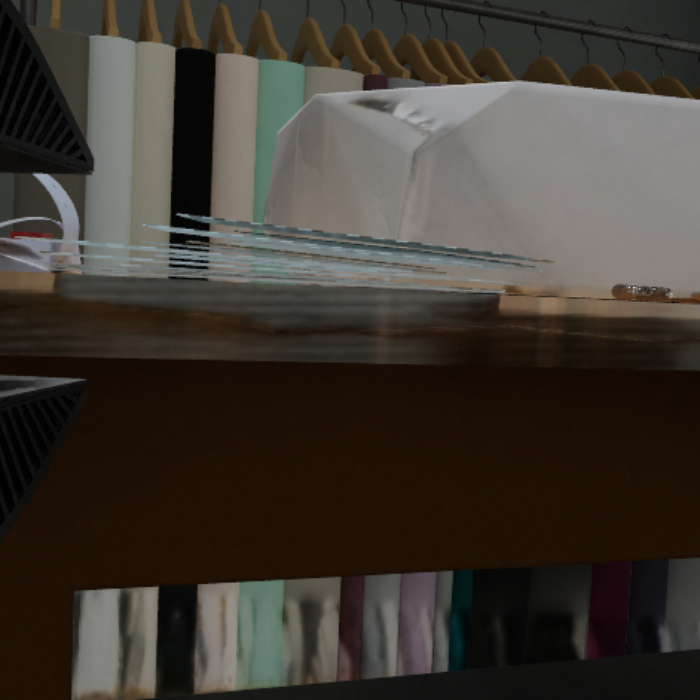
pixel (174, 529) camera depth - 348 mm
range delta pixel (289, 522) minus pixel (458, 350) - 67 mm
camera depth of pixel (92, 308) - 263 mm
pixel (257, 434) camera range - 354 mm
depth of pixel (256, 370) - 352 mm
